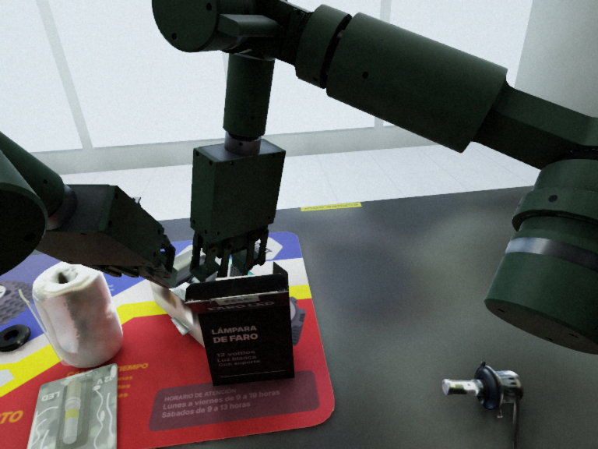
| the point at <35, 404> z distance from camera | 43.8cm |
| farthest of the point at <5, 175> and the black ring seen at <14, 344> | The black ring seen at <14, 344> |
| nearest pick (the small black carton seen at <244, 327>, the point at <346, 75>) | The point at <346, 75> |
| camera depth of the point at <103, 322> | 46.1cm |
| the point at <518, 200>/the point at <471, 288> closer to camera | The point at <471, 288> |
